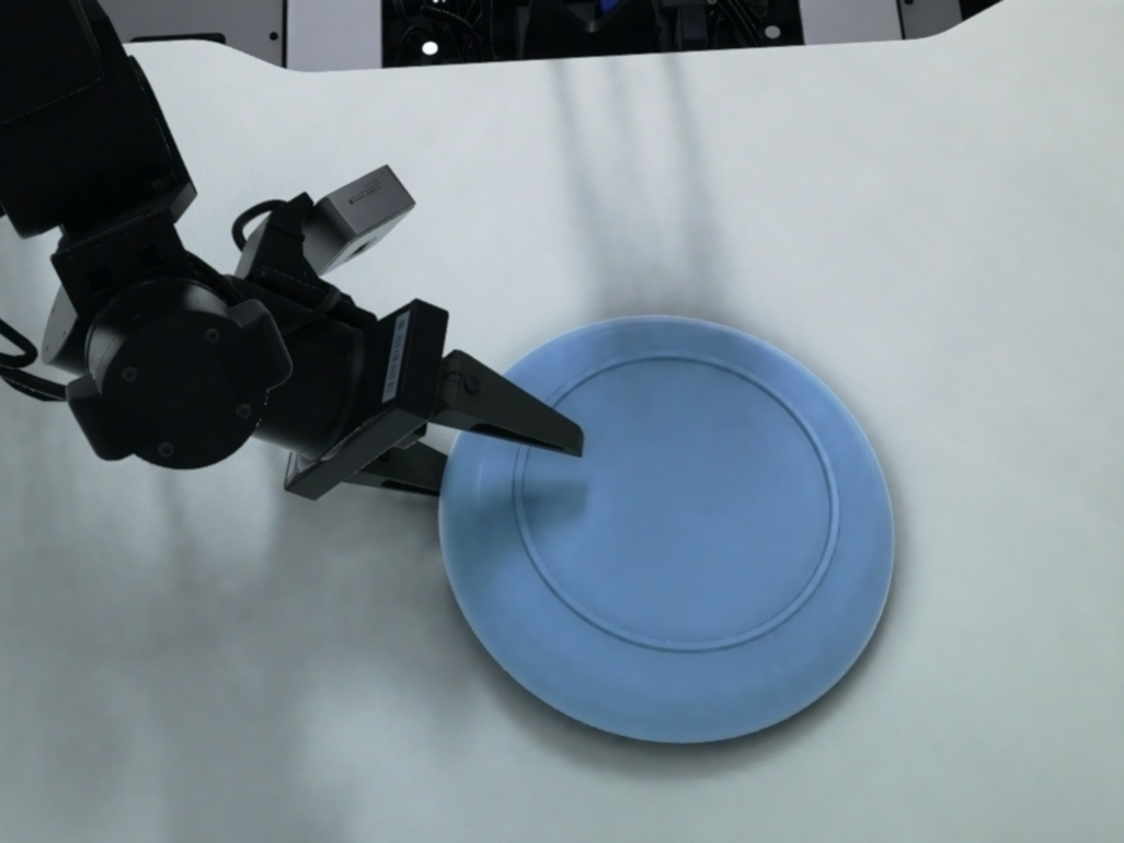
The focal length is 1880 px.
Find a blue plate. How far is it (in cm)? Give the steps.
Location: (632, 565)
Endpoints: (542, 700), (795, 360)
Size in pixels = √((795 − 542)² + (700 − 360)²) = 424 px
Physical size ≈ 18.8 cm
Depth = focal length × physical size / size in pixels = 1880 × 18.8 / 424 = 83.4 cm
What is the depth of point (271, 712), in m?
0.79
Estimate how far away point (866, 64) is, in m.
0.93
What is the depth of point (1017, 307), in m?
0.86
